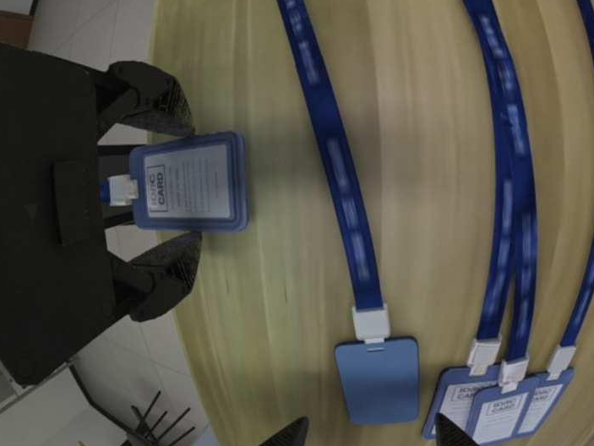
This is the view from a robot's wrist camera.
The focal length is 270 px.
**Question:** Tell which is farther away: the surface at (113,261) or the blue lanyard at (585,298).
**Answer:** The blue lanyard at (585,298).

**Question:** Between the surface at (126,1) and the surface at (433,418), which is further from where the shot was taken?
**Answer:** The surface at (126,1).

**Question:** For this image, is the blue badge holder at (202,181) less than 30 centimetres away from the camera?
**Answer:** Yes.

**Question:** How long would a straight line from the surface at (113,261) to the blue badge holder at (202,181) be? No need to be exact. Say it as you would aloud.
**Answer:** Ten centimetres.

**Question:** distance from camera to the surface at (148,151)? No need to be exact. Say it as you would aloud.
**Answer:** Nineteen centimetres.

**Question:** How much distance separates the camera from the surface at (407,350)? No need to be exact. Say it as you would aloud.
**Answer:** Eighteen centimetres.

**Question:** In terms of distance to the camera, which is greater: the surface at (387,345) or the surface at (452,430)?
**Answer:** The surface at (387,345).

